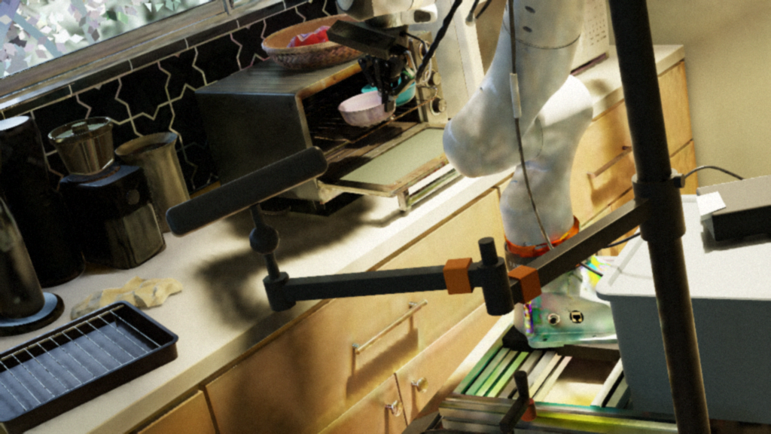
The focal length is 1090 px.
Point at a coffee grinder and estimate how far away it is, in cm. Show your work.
Pixel: (85, 193)
Opposite edges: (82, 119), (132, 268)
Span in pixels = sqrt((132 - 82)**2 + (268 - 119)**2) = 157 px
Physical span ~ 30.0 cm
Depth = focal length * physical span / span in pixels = 1090 * 30.0 / 157 = 208.3 cm
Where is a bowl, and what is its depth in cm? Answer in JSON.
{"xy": [353, 109], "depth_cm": 212.5}
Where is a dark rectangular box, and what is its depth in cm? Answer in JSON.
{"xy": [738, 212], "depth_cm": 153.2}
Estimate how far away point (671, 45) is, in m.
2.767
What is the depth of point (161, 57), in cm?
234.6
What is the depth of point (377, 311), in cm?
197.5
